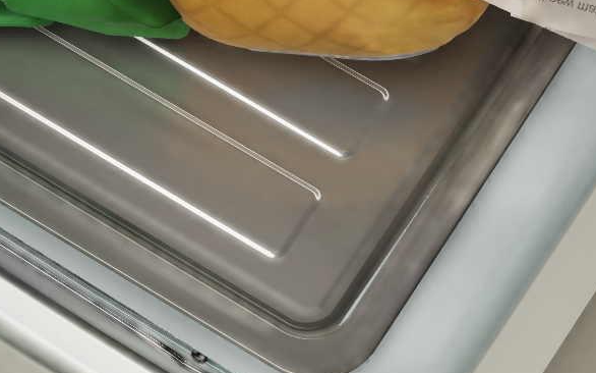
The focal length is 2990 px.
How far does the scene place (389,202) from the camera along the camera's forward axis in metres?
0.803

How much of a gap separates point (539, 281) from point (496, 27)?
0.072m

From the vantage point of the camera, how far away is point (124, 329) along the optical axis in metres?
0.794

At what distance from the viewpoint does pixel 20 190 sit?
2.588 feet

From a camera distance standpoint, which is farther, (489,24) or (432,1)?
(489,24)

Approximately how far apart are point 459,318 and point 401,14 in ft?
0.267

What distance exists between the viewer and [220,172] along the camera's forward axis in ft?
2.638

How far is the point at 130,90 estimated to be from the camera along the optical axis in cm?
81.3

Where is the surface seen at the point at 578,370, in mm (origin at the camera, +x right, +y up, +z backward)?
(93, -61, -994)

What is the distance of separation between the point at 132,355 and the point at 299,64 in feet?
0.300

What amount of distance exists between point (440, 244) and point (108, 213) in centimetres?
9.0

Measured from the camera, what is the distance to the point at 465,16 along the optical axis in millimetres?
779

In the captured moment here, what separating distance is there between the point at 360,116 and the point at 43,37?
0.294 ft

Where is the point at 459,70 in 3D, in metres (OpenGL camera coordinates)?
(0.044, 0.032, -0.819)

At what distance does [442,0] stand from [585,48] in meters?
0.064

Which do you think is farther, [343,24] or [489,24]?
[489,24]

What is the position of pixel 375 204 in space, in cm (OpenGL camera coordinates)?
(2.1, -0.5, -80.3)

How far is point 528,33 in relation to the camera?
32.44 inches

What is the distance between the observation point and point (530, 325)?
2.786ft

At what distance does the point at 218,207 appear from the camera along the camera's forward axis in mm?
800
